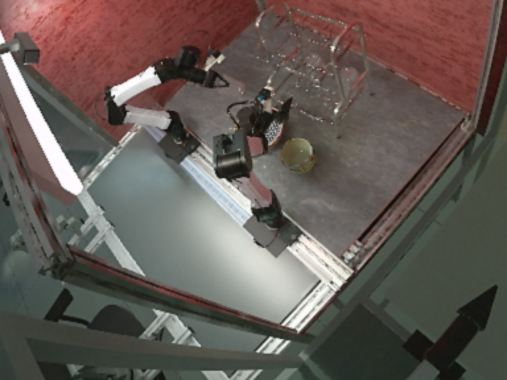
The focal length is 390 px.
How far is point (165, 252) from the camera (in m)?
1.425
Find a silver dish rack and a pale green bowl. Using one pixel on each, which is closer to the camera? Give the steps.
Silver dish rack: pixel (346, 29), depth ≈ 108.3 cm
Pale green bowl: pixel (296, 152), depth ≈ 138.4 cm
Comparison: 108.3 < 138.4
Closer to the camera: silver dish rack
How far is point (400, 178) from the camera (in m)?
1.313
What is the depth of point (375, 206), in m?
1.299
